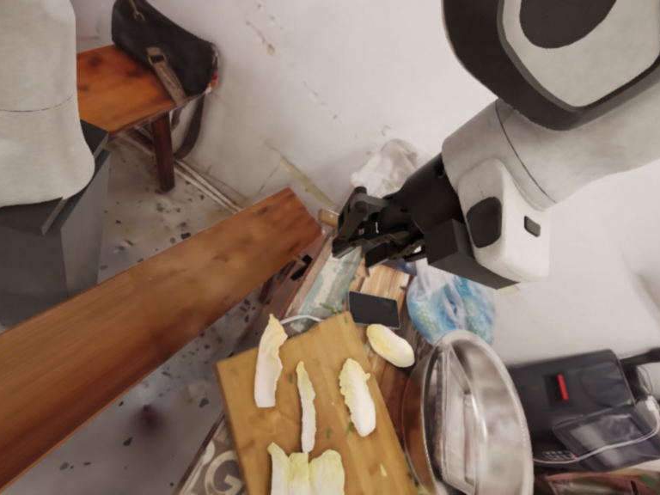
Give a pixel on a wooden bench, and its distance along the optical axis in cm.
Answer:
[43, 356], 56.4 cm

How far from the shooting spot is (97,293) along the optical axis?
2.093 ft

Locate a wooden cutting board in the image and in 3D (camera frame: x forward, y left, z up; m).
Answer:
(326,355), at (0.516, -0.002, -0.189)

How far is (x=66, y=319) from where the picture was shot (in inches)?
23.57

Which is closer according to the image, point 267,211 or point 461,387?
point 461,387

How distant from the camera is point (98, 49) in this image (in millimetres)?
838

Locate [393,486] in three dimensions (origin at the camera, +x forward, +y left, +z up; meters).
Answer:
(0.484, -0.112, -0.403)

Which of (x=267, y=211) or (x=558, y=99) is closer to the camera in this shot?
(x=558, y=99)

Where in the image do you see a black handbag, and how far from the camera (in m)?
[154,39], 0.861 m

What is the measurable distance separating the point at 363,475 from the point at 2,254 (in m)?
0.63

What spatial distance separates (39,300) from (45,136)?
0.49 m

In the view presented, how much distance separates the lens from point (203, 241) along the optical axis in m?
0.80

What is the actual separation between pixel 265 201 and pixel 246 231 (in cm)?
13.0

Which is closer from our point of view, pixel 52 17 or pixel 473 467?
pixel 52 17

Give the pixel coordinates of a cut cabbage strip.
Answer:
(303,381)

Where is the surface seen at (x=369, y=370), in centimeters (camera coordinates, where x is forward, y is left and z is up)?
(55.0, -8.1, -23.4)

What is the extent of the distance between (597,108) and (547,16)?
0.05 metres

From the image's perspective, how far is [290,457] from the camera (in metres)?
0.42

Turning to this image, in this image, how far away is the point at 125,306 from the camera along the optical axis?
65.3cm

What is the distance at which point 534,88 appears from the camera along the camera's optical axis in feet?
0.41

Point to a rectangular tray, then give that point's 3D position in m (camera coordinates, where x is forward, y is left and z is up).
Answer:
(464, 457), at (0.606, -0.299, -0.458)

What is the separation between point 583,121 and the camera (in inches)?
5.28
